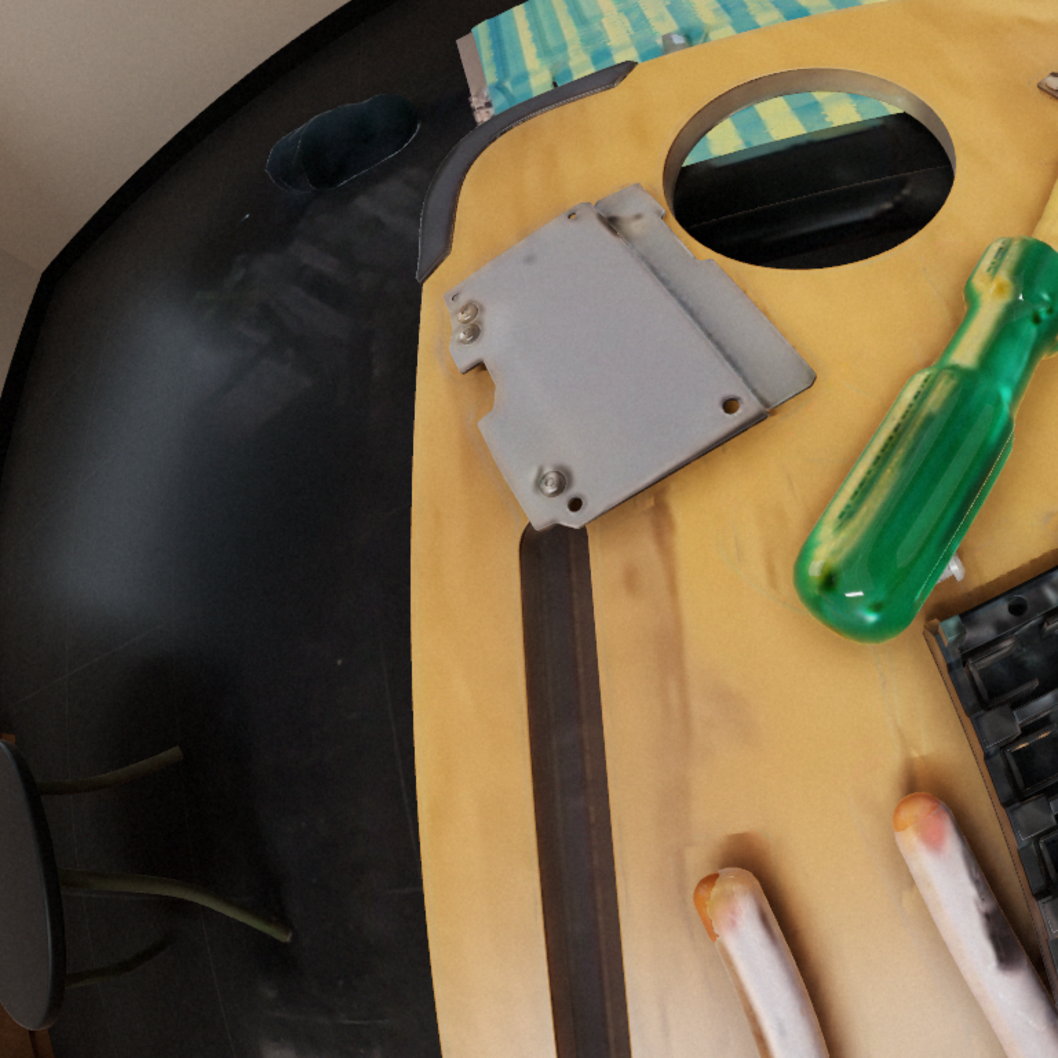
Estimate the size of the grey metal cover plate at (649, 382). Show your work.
True size ≈ 7.1 cm
Edge pixels: (478, 426), (730, 277)
Size in the image = √((730 − 478)² + (426 − 277)²) = 293 px
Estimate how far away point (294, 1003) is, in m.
0.911
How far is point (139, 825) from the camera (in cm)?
117.6
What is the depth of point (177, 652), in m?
1.249
